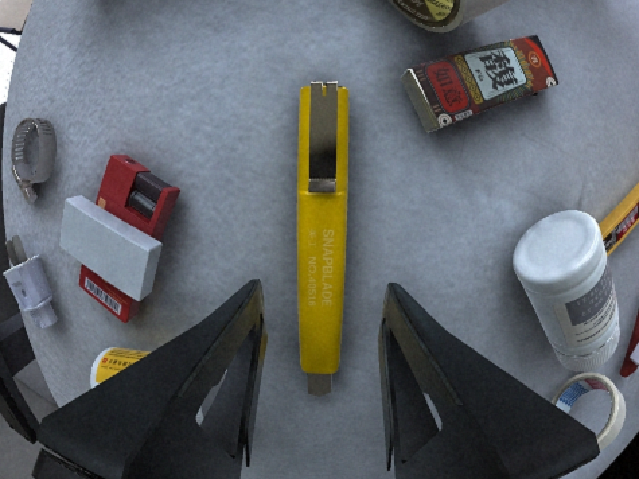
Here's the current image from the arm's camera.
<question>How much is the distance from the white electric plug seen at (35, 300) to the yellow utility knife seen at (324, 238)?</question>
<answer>6.7 inches</answer>
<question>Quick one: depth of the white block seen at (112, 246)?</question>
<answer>3.6 inches</answer>
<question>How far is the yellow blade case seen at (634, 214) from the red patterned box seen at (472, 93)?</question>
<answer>5.0 inches</answer>
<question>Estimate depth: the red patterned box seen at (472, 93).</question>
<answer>3.3 inches</answer>
